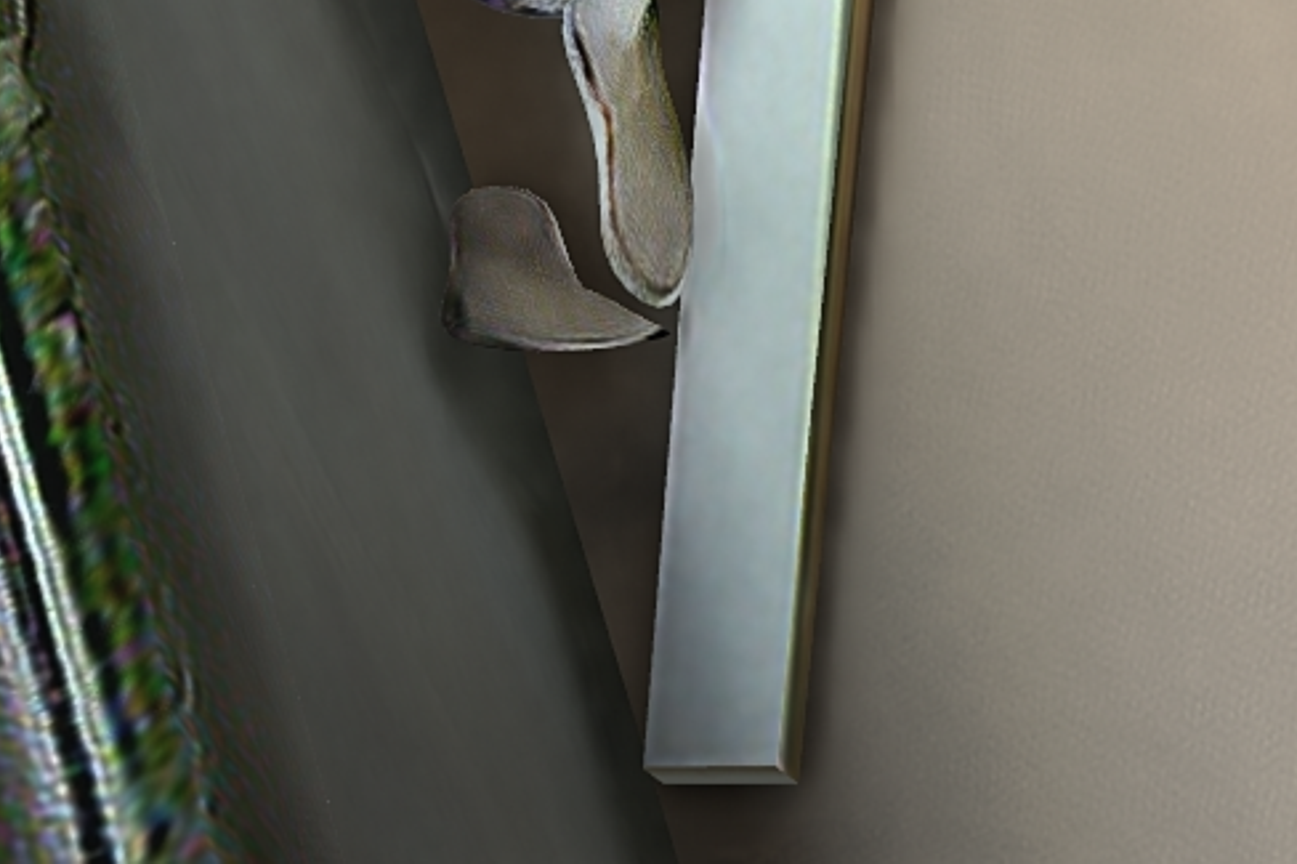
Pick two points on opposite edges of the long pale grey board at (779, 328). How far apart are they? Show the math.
Real size ≈ 5.0 cm
Opposite edges: (680, 321), (842, 334)
Apparent size = √((842 − 680)² + (334 − 321)²) = 163 px
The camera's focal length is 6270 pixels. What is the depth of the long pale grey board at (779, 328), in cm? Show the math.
Distance from the camera = focal length × real size / apparent size = 6270 × 5.0 / 163 = 192.3 cm
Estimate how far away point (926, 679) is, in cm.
188.3
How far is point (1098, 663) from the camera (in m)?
1.862
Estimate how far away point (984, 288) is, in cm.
192.1
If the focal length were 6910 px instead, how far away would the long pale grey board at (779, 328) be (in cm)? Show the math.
Distance from the camera = focal length × real size / apparent size = 6910 × 5.0 / 163 = 212.0 cm
